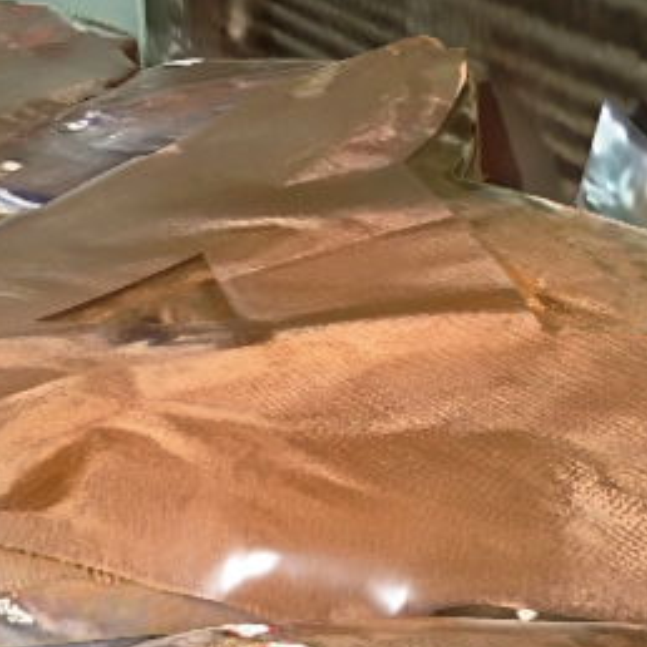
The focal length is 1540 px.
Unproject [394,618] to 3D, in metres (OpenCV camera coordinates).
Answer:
(0.018, 0.074, 0.390)

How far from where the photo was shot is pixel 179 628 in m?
0.416

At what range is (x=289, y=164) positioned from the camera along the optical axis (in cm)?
62.7

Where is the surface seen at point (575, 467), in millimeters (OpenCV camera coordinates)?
(71, 40, 432)

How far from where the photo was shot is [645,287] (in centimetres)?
51.9

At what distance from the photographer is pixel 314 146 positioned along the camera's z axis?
638mm

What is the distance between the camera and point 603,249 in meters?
0.547

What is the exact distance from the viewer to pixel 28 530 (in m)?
0.415

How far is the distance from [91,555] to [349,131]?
282 millimetres

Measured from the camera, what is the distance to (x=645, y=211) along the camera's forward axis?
1.911ft

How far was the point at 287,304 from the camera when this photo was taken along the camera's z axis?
1.687ft

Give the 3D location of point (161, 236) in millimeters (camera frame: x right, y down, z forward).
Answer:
(-60, -33, 577)

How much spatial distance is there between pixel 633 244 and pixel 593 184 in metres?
0.068

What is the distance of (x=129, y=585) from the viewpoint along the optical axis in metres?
0.413
